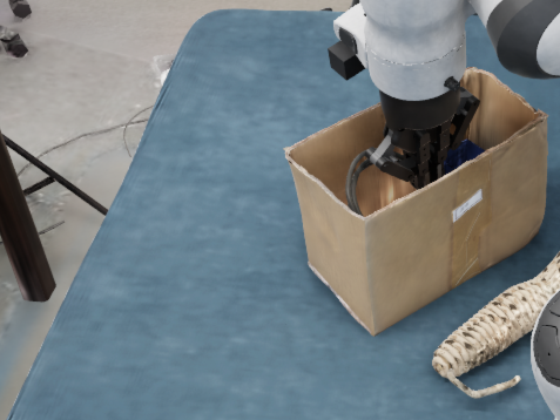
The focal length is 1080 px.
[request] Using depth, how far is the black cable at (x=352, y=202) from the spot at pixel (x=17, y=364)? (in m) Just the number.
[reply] 1.259
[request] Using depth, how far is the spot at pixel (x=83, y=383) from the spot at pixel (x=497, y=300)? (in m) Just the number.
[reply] 0.411
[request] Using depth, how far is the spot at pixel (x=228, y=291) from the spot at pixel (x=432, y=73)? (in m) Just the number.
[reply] 0.346
